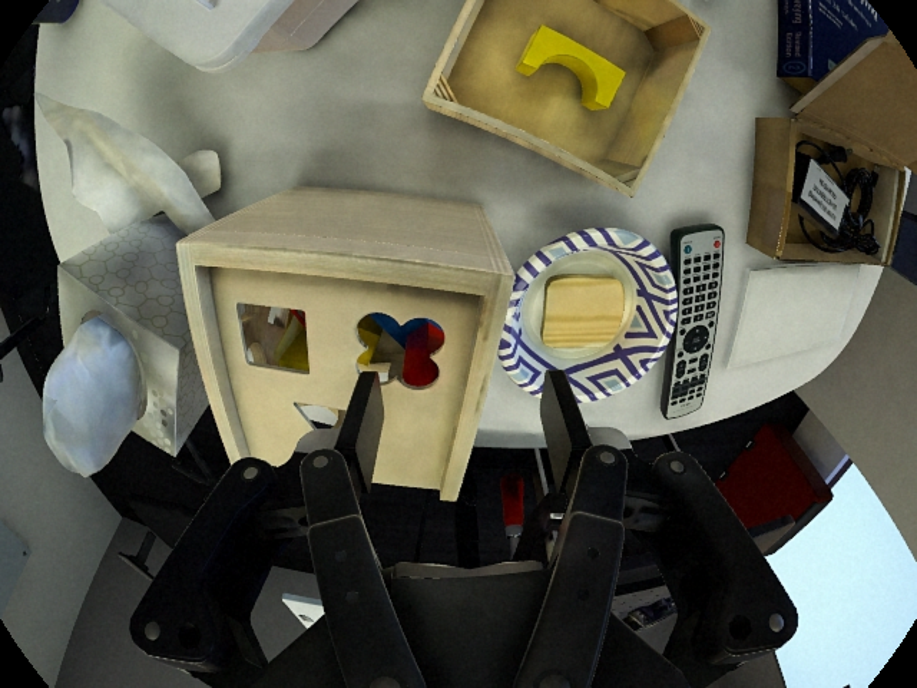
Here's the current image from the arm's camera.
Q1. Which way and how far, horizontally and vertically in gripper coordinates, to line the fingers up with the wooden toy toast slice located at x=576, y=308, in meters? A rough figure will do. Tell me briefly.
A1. Shift 0.09 m to the right and 0.04 m down.

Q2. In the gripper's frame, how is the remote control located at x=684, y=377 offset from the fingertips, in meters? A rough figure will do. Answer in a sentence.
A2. Move the gripper 0.22 m to the right, 0.11 m down and 0.15 m forward.

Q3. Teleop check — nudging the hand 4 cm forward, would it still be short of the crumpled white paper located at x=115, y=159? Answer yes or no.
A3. yes

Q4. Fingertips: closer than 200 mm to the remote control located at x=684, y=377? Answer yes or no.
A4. no

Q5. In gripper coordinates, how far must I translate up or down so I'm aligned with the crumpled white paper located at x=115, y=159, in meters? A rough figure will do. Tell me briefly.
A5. You'd move 0.11 m up.

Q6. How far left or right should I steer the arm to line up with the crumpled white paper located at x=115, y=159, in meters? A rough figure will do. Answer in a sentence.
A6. The side offset from the fingertips to the crumpled white paper located at x=115, y=159 works out to 0.24 m to the left.

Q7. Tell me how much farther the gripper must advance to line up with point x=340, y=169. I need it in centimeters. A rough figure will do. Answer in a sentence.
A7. To be level with point x=340, y=169, the gripper must still advance 16 cm.

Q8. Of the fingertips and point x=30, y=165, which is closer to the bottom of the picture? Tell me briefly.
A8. The fingertips are closer to the bottom edge than point x=30, y=165.

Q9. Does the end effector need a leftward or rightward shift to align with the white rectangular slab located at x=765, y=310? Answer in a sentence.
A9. To reach the white rectangular slab located at x=765, y=310, the hand has to go right.

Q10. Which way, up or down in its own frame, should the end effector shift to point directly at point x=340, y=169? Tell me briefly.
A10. You'd move up.

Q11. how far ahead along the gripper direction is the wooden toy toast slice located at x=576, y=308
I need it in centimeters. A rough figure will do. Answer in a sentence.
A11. Only counting the approach direction, the wooden toy toast slice located at x=576, y=308 is forward of the fingertip plane by 15 cm.

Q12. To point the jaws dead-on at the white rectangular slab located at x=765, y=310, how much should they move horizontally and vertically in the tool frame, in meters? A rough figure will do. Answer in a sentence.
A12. Move the gripper 0.32 m to the right and 0.04 m down.

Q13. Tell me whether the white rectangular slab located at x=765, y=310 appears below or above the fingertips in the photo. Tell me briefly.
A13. The white rectangular slab located at x=765, y=310 appears above the fingertips in the photo.

